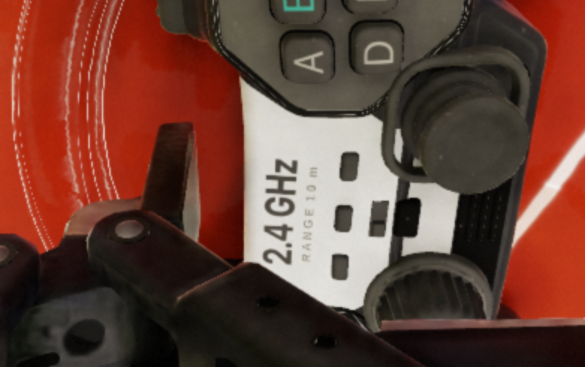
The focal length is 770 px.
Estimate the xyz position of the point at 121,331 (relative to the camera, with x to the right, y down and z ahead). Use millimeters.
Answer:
(-25, 22, 111)

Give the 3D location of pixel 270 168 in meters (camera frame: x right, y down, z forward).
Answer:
(-0.004, -0.003, 0.149)

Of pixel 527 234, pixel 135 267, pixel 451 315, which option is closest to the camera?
pixel 135 267

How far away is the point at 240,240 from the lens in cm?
19.6

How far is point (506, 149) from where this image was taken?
0.13 metres

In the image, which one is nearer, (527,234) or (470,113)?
(470,113)

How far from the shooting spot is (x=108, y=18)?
0.17 metres

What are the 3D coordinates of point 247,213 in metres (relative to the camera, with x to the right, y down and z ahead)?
(-0.009, 0.006, 0.156)

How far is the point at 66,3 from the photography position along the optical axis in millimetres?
160

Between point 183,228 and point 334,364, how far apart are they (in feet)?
0.15

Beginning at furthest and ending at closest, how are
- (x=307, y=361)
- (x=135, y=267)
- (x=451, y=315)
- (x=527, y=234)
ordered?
(x=527, y=234) > (x=451, y=315) > (x=135, y=267) > (x=307, y=361)

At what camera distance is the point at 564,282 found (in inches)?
8.22

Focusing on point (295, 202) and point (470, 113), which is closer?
point (470, 113)

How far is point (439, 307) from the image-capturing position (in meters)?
0.15

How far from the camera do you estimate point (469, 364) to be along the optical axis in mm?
92

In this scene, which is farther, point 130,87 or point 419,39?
point 130,87

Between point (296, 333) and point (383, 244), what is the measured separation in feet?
0.24

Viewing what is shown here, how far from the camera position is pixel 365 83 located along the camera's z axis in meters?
0.14

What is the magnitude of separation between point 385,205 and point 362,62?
0.102 feet

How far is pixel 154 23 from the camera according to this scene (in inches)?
6.67

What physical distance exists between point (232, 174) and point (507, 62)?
75 millimetres
